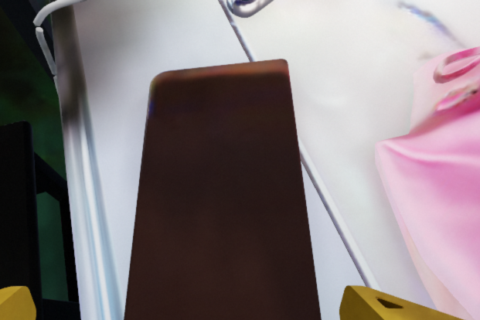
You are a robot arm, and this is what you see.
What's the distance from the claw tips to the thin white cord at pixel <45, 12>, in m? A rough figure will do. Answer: The gap is 0.21 m.
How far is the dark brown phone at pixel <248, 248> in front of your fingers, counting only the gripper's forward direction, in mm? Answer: Around 31 mm forward.
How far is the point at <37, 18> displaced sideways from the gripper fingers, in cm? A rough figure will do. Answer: Roughly 11 cm left.
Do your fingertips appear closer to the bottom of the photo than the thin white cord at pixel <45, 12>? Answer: Yes.
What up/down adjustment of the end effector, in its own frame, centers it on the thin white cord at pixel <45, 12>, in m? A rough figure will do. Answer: It's 0.08 m up.
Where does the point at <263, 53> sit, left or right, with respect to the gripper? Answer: The answer is right.
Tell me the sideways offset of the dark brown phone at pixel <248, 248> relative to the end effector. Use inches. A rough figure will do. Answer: About 1 in right, I think.
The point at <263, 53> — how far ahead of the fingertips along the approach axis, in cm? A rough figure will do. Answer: About 13 cm, forward only.
